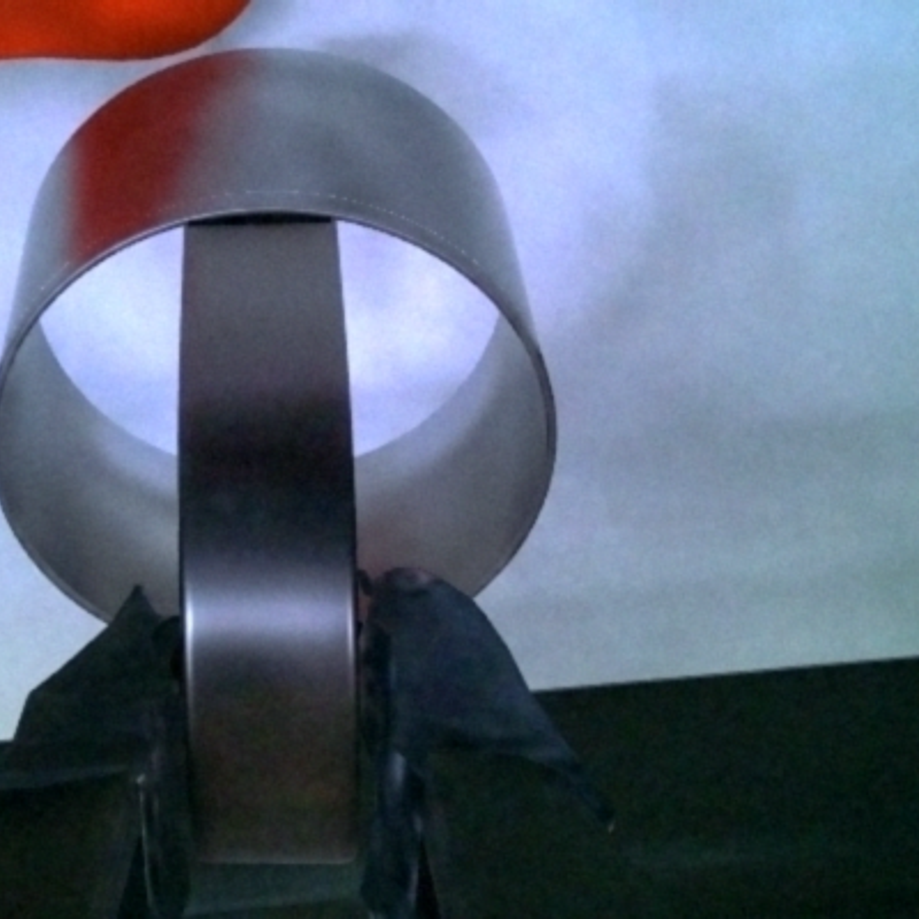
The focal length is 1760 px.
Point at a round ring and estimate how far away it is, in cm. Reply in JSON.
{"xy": [214, 127], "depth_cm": 16.8}
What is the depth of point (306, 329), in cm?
14.3
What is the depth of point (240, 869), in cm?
33.5
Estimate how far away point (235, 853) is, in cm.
14.6
